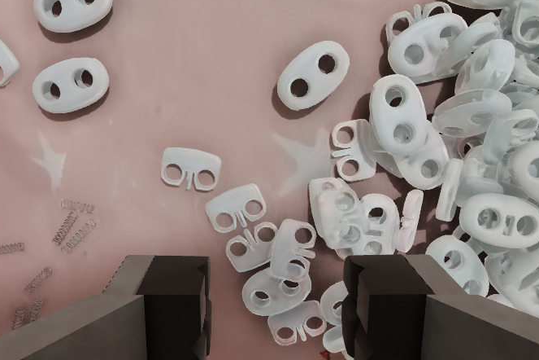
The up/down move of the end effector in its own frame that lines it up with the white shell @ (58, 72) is 1.6 inches up.
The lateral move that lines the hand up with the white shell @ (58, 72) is 2.3 inches to the left.
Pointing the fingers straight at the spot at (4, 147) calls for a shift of 3.2 inches to the left and 0.7 inches up.
